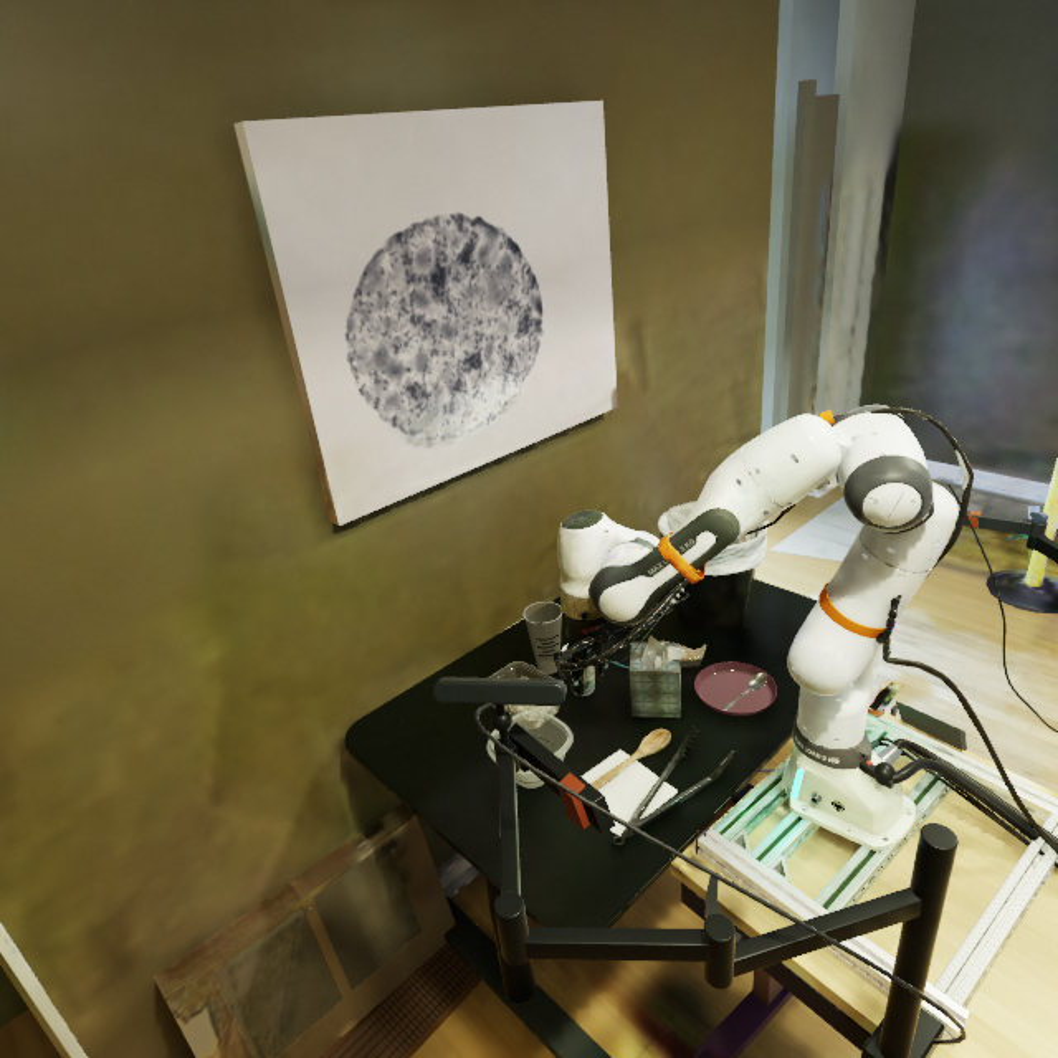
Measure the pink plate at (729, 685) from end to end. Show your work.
True span ≈ 18.9 cm
Endpoints: (694, 688), (776, 688)
Apparent span = 776 - 694 = 82 px
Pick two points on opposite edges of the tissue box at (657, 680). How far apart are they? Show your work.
True span ≈ 11.1 cm
Endpoints: (630, 680), (680, 680)
Apparent span = 680 - 630 = 50 px
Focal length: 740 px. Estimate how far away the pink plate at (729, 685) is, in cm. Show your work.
Distance = focal length · true span / apparent span = 740 · 18.9 / 82 = 170.6 cm
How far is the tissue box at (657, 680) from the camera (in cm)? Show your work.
Distance = focal length · true span / apparent span = 740 · 11.1 / 50 = 164.3 cm
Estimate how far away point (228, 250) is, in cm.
131.5
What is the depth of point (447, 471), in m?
1.738
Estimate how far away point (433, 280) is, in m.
1.574
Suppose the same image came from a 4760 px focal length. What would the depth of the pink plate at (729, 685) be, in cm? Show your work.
Distance = focal length · true span / apparent span = 4760 · 18.9 / 82 = 1097.1 cm
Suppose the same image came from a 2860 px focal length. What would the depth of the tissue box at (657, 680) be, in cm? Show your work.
Distance = focal length · true span / apparent span = 2860 · 11.1 / 50 = 634.9 cm
